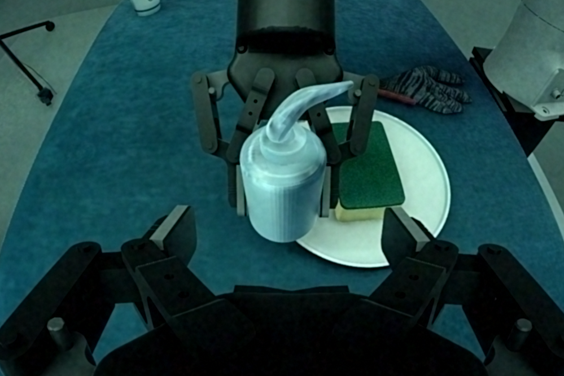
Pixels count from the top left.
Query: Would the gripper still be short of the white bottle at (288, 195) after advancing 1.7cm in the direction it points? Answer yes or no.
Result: Yes
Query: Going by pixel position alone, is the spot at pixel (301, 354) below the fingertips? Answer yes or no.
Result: Yes.
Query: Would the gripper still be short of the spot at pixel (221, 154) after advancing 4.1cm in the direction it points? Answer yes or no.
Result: Yes
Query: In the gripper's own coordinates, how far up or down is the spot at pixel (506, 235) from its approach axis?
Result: The up/down offset of the spot at pixel (506, 235) from the tool axis, in the gripper's own frame, is 9.4cm down.
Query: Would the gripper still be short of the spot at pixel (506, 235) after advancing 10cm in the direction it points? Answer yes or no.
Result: Yes
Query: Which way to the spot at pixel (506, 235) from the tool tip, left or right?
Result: Relative to the gripper, the spot at pixel (506, 235) is on the right.
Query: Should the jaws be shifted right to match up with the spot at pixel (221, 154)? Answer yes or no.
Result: No
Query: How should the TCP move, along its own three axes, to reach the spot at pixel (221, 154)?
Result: The fingertips will meet the spot at pixel (221, 154) after a gripper-frame move of 4.7cm left, 1.2cm up and 8.8cm forward.
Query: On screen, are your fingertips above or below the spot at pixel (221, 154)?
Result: In the picture, the fingertips are below the spot at pixel (221, 154).
